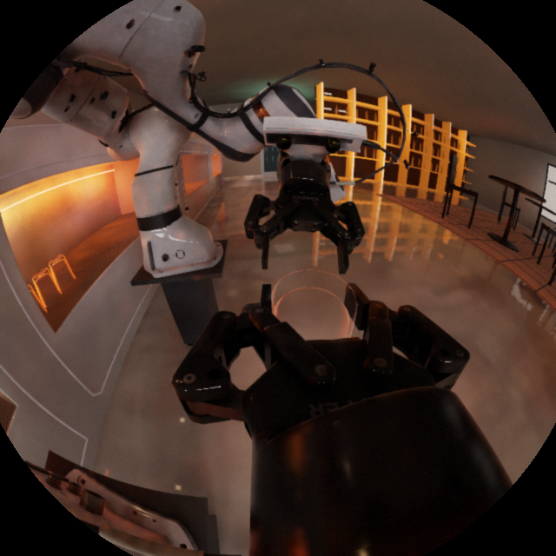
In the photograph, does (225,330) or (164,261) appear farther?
(164,261)

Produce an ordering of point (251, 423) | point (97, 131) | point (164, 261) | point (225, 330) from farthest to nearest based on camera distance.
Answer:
1. point (164, 261)
2. point (97, 131)
3. point (225, 330)
4. point (251, 423)

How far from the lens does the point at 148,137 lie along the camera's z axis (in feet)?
1.008

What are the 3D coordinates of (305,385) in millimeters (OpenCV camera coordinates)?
(10, 40, 74)

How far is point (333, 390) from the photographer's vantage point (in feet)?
0.233

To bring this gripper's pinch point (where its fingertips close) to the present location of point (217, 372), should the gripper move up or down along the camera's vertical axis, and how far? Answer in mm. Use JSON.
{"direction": "down", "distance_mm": 26}

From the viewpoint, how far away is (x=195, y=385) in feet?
0.226

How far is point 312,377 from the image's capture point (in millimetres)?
71

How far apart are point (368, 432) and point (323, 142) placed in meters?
0.295

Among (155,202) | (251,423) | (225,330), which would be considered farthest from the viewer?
(155,202)

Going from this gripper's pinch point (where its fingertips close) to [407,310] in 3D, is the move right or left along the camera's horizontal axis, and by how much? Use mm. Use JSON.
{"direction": "right", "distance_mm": 56}

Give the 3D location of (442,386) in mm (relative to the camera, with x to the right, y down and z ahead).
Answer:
(82, 54, 76)

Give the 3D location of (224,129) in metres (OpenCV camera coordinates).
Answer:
(-0.089, -0.249, 0.294)

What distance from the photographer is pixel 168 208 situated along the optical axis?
1.412ft

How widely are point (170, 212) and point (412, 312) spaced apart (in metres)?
0.488

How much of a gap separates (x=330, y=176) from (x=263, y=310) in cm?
27.9

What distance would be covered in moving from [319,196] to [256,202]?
8.6 cm

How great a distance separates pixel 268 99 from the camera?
24.9cm

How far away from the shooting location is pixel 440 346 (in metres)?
0.083

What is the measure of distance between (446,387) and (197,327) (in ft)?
2.028

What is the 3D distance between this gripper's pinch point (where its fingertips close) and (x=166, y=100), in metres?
0.300

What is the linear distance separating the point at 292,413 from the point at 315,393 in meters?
0.013

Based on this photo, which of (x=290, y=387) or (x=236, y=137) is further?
(x=236, y=137)

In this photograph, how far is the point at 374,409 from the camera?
1.45 inches

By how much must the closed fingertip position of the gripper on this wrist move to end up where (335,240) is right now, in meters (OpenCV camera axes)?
(0.051, -0.061, 0.099)

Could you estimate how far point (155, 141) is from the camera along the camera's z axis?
1.038 feet

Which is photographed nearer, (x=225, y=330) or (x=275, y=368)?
(x=275, y=368)
